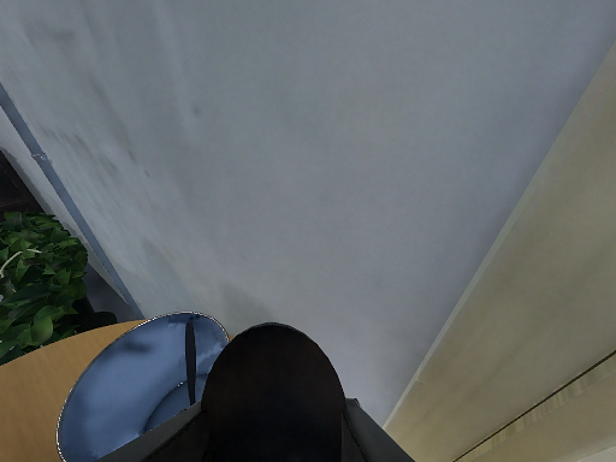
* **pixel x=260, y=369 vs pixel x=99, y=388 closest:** Pixel x=260, y=369.
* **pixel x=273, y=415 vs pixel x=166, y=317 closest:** Pixel x=273, y=415.
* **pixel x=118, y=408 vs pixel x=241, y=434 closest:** Pixel x=241, y=434.
